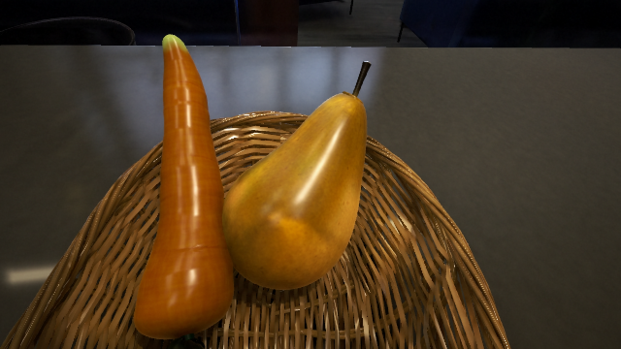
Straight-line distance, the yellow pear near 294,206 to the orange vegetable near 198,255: 4.3 cm.
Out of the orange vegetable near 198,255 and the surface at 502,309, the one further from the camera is the surface at 502,309.
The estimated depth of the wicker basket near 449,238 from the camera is 13.1 cm.
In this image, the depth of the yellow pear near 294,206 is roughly 13.1 cm.
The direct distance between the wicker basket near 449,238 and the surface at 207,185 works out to 10.7 cm.
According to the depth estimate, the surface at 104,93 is 29.0 cm from the camera.
